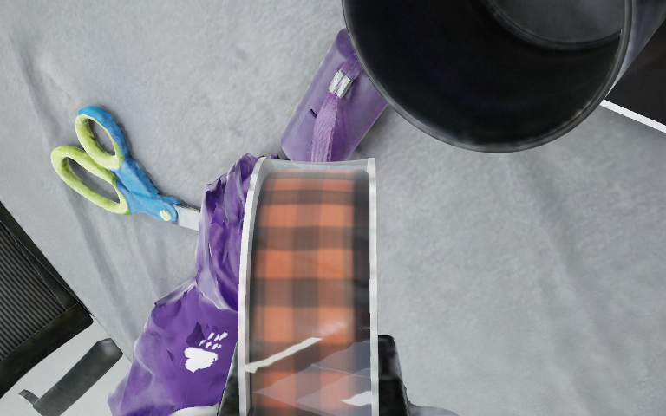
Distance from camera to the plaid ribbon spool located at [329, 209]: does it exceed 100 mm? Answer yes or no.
Yes.
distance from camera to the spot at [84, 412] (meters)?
Looks like 1.83 m.
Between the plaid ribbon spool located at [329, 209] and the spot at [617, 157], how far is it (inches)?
I'd say 8 in.
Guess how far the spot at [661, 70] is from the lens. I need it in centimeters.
Its depth is about 28 cm.
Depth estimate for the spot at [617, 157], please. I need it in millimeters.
About 327 mm.
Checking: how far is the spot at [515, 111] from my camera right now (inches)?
That's 9 in.
